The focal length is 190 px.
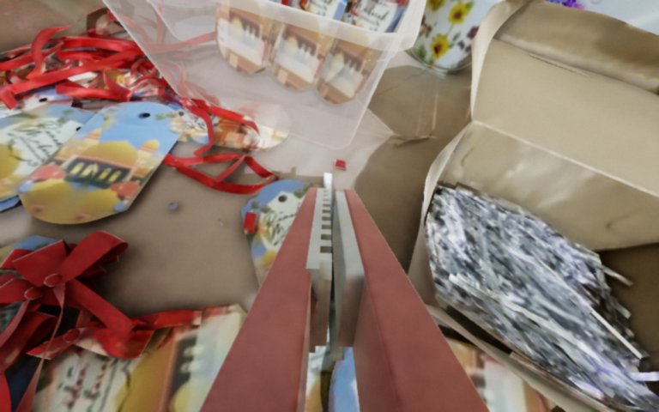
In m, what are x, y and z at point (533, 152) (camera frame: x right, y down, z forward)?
(0.120, -0.032, 0.114)

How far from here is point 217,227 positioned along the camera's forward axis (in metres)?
0.120

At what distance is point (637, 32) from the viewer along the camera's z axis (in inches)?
4.84

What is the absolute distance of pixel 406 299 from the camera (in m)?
0.025

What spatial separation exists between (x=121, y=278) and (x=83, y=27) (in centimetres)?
25.4

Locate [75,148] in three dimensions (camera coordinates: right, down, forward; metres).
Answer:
(-0.165, -0.038, 0.125)

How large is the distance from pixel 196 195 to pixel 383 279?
141 mm

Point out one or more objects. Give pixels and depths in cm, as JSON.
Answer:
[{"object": "gift tag", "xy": [19, 132], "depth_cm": 12.2}, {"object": "red ribbon bow", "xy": [87, 339], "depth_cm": 8.4}, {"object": "silver foil twist ties", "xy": [510, 268], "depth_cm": 11.1}]

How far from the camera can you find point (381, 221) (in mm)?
134

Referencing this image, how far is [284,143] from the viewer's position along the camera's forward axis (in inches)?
6.19

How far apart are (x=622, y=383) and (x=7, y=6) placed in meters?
0.450

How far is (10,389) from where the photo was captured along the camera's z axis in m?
0.078

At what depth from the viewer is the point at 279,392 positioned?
0.052ft

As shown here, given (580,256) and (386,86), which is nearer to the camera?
(580,256)

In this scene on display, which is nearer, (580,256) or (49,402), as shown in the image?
(49,402)

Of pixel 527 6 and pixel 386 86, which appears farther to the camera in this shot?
pixel 386 86

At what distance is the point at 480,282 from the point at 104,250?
188mm

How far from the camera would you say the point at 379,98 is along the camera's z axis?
0.199 meters
